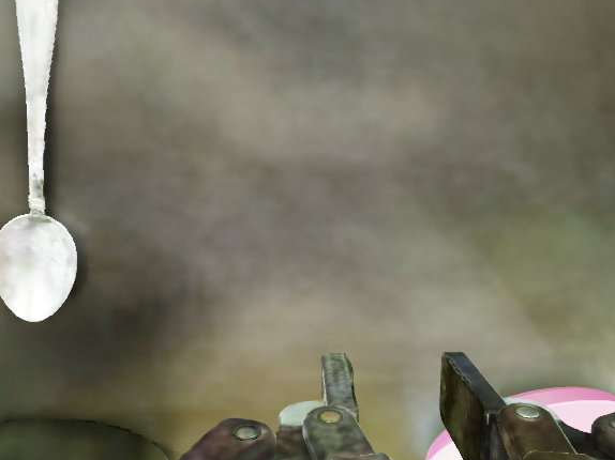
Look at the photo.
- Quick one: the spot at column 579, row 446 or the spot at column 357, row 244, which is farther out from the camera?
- the spot at column 357, row 244
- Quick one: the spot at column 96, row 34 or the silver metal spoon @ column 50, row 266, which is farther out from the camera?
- the silver metal spoon @ column 50, row 266
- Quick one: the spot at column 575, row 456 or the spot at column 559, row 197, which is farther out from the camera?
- the spot at column 559, row 197
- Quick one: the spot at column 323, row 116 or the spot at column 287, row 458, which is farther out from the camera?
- the spot at column 323, row 116
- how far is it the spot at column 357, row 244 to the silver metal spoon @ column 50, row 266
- 151 millimetres
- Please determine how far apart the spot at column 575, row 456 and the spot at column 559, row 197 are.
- 204 millimetres
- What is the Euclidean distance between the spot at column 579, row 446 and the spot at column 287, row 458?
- 64 millimetres
